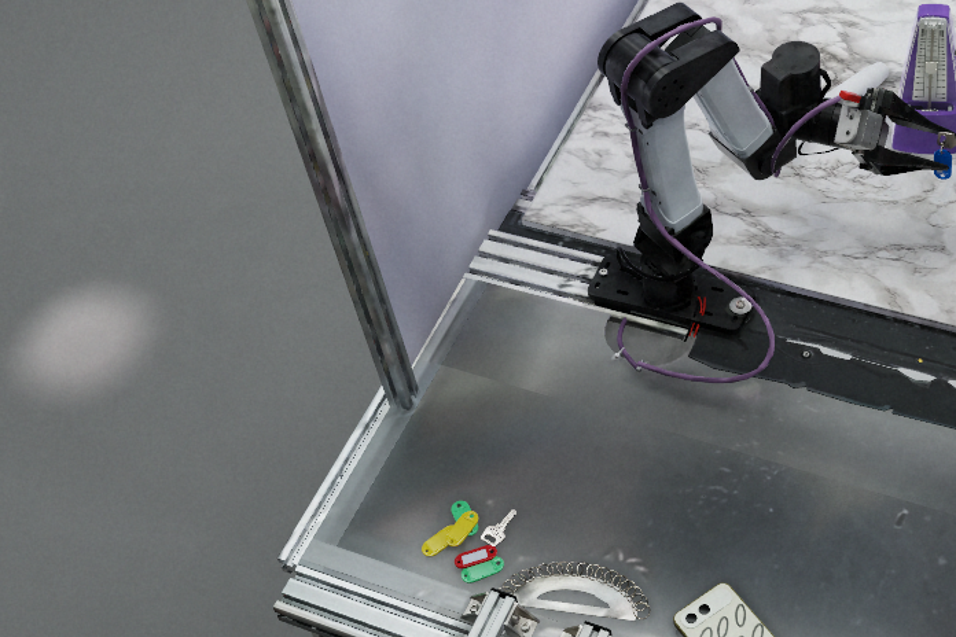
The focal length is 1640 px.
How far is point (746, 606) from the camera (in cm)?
172.8
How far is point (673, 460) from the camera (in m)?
1.88
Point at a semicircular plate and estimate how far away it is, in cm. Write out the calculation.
Pixel: (522, 592)
Edges: (509, 578), (645, 596)
Span in the image = sqrt((645 - 509)**2 + (596 - 578)**2) = 137 px
Physical span ~ 15.2 cm
Depth = focal length * physical span / span in the image = 1640 * 15.2 / 137 = 182.0 cm
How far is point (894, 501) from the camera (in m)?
1.80
